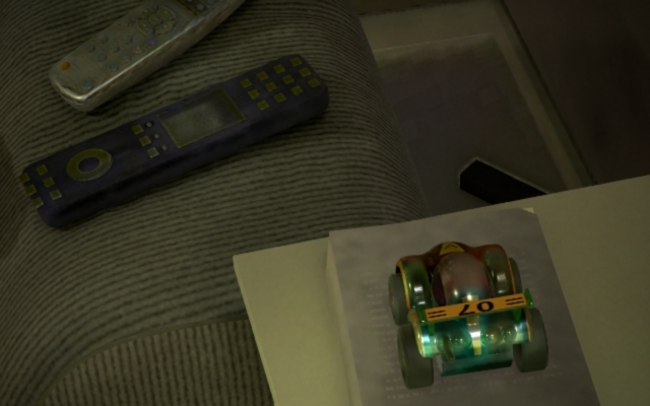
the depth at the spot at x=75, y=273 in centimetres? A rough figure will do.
Estimated at 95 cm.
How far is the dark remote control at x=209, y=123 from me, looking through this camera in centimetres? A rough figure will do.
I'd say 100 cm.
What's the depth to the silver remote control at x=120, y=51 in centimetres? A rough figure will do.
I'd estimate 105 cm.
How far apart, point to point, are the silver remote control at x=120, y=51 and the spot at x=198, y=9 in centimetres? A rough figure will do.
Roughly 6 cm in a straight line.
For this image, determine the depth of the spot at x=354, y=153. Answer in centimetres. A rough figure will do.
The depth is 102 cm.
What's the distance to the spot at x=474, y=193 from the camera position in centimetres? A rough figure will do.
Looks like 198 cm.
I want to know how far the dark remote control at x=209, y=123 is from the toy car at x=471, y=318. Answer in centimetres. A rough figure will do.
Somewhere around 34 cm.
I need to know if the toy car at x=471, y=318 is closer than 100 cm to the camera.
Yes
